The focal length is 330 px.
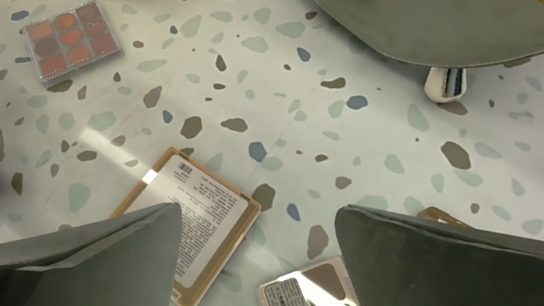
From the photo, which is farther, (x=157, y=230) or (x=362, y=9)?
(x=362, y=9)

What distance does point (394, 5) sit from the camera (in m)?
0.208

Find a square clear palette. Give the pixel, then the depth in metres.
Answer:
(66,39), 0.236 metres

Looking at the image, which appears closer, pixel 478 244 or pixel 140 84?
pixel 478 244

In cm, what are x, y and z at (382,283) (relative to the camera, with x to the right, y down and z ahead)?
(2.5, 3.0, 7.9)

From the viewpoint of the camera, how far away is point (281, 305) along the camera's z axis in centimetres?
17.1

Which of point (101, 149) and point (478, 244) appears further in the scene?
point (101, 149)

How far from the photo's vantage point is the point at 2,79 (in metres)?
0.231

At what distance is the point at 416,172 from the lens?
22.2 cm

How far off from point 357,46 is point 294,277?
0.183 meters

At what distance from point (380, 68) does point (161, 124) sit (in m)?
0.169

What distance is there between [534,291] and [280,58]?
0.762 feet

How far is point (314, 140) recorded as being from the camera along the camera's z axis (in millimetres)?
227

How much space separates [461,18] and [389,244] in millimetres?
159

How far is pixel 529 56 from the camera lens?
0.178 m

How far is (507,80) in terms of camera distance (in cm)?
25.9

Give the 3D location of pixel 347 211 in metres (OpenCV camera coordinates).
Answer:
(0.021, 0.017, 0.098)

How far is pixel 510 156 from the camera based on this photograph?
0.761 ft
